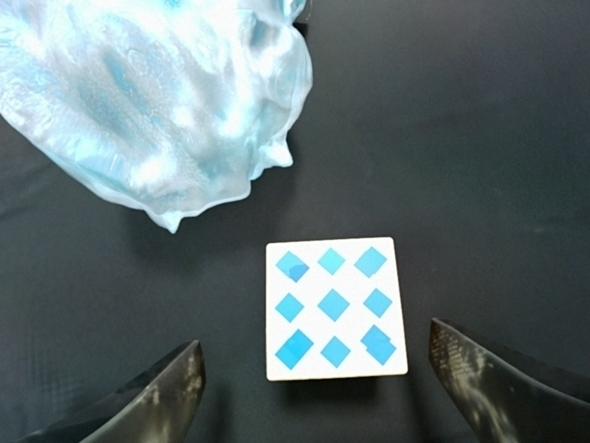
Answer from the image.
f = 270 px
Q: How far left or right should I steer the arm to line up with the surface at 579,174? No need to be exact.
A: Right 7 in
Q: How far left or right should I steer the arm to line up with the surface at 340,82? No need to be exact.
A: Right 1 in
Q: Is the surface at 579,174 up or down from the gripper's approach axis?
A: Up
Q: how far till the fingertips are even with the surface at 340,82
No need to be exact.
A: 5 in
